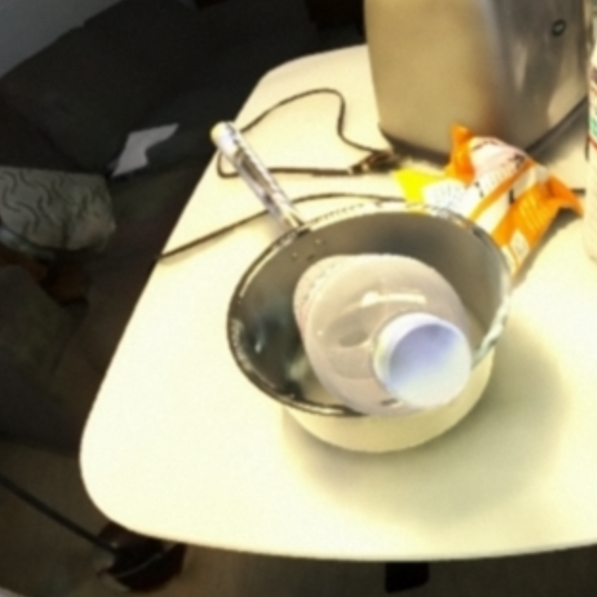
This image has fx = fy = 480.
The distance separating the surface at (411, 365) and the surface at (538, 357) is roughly 19 cm.
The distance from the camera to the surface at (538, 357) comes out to 27 cm.
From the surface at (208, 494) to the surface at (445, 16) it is 38 cm.
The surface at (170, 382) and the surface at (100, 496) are 10 cm apart.
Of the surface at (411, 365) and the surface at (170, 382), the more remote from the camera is the surface at (170, 382).
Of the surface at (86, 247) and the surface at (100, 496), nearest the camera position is the surface at (100, 496).
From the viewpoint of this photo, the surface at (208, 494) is 28 cm away.
